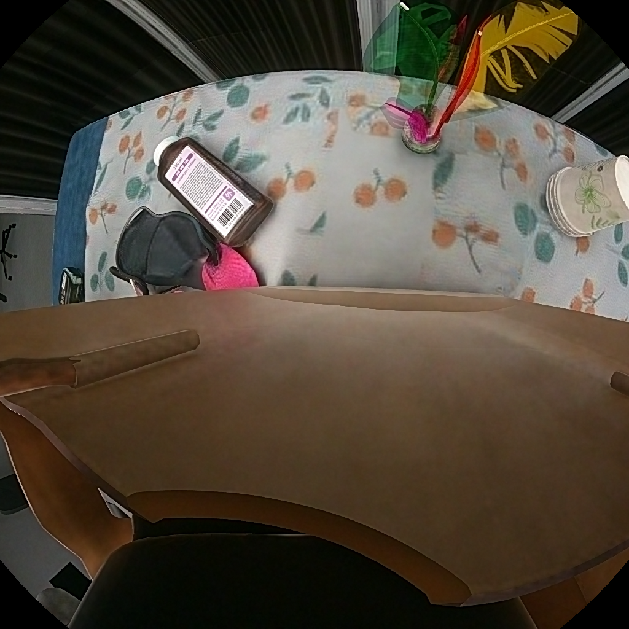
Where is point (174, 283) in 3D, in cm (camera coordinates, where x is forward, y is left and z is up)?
(27.4, 15.4, 3.4)

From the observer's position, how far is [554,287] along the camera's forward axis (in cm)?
21.0

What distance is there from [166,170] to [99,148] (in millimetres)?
251

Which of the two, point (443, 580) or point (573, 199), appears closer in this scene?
point (443, 580)

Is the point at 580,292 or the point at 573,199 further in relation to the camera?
the point at 580,292

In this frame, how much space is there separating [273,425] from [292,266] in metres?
0.25

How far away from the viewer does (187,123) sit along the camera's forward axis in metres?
0.26

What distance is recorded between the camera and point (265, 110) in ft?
0.79

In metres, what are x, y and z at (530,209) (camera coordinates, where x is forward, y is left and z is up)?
(0.203, -0.218, 0.107)

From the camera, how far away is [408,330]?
0.304 ft

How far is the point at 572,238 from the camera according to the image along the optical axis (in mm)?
195

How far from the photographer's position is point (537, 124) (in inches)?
7.01

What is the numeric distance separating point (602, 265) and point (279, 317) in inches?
14.25

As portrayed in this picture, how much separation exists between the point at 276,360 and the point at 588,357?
0.09 m

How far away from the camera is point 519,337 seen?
0.268 ft

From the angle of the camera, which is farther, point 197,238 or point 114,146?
point 114,146

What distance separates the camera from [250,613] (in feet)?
0.04
